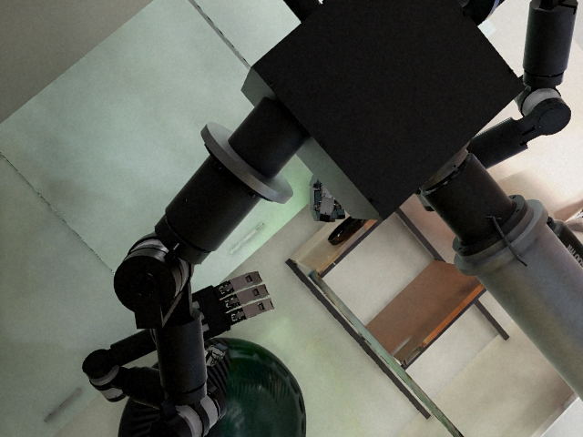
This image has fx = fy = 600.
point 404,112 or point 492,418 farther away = Point 492,418.
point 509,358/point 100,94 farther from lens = Point 509,358.
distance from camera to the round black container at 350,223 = 5.3 feet.
